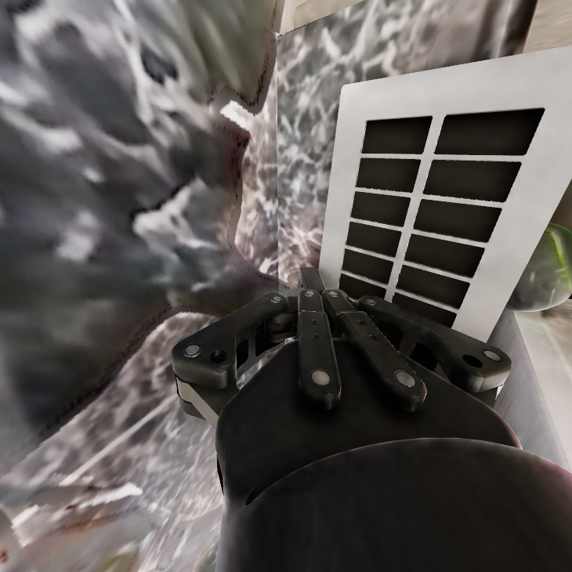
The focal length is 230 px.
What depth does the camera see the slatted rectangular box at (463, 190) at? 10.2 cm
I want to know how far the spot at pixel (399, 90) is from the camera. 9.8 cm
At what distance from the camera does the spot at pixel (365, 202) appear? 13.0 cm
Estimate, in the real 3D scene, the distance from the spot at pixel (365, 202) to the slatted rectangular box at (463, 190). 4.4 cm
